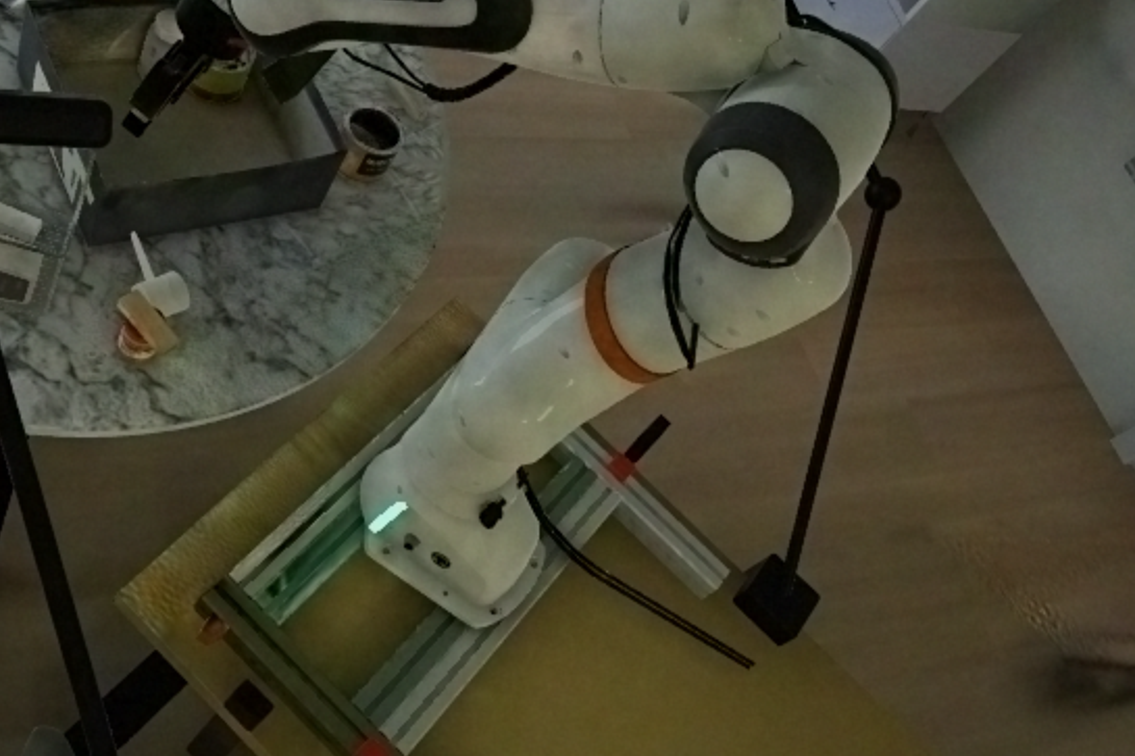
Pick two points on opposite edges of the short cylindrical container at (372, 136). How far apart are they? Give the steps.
Real span ≈ 10.2 cm
Edges: (372, 102), (372, 181)
Span in pixels = 181 − 102 = 79 px
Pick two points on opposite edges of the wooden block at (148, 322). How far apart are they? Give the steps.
Real span ≈ 7.7 cm
Edges: (126, 296), (171, 349)
Span in pixels = √((171 − 126)² + (349 − 296)²) = 70 px
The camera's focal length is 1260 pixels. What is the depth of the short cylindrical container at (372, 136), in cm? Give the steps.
Distance = focal length × real span / span in pixels = 1260 × 10.2 / 79 = 162.7 cm
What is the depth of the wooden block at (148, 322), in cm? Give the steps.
Distance = focal length × real span / span in pixels = 1260 × 7.7 / 70 = 138.6 cm
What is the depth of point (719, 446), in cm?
264.7
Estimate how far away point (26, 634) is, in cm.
192.6
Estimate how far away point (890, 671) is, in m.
2.497
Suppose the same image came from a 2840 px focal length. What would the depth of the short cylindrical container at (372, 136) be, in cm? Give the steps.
Distance = focal length × real span / span in pixels = 2840 × 10.2 / 79 = 366.7 cm
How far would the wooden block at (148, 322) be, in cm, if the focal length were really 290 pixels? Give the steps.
Distance = focal length × real span / span in pixels = 290 × 7.7 / 70 = 31.9 cm
